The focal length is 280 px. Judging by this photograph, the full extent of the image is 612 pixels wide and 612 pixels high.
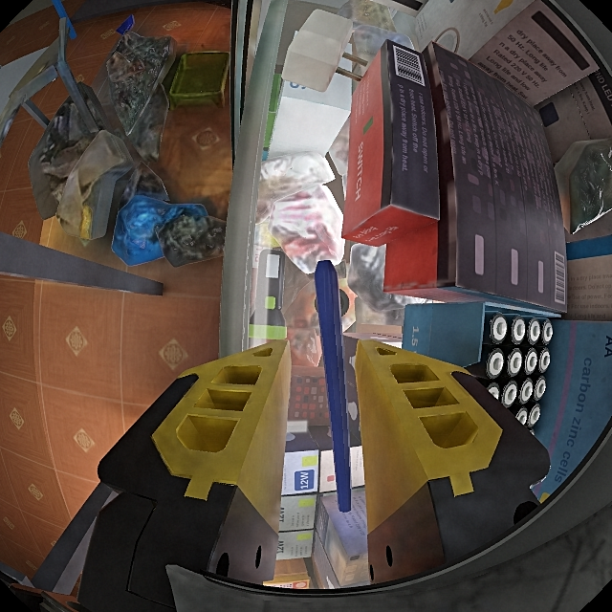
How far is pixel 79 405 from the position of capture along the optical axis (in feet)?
2.558

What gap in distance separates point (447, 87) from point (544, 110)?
113 mm

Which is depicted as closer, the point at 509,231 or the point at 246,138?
the point at 509,231

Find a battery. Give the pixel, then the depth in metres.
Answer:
[533,334], 0.099 metres

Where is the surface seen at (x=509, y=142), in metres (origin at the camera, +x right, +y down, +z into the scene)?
(0.098, -0.079, 0.095)

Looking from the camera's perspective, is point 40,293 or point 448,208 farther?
point 40,293

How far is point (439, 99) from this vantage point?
0.090m

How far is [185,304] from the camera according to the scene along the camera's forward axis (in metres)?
0.881

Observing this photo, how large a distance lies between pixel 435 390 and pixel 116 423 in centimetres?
112.5

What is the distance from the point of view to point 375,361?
0.074 meters

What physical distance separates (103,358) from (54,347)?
0.780 ft

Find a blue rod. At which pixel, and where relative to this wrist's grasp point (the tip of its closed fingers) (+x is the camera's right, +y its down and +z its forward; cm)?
[333,387], offset (0.6, 2.1, 2.6)

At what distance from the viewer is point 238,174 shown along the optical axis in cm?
12.7

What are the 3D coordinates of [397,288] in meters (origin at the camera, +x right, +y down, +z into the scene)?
(0.041, -0.008, 0.123)

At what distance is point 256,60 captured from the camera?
12.9cm

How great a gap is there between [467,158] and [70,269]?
1.593 ft

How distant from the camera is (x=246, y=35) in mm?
159

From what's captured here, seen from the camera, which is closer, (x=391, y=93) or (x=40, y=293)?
(x=391, y=93)

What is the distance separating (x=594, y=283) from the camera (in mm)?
90
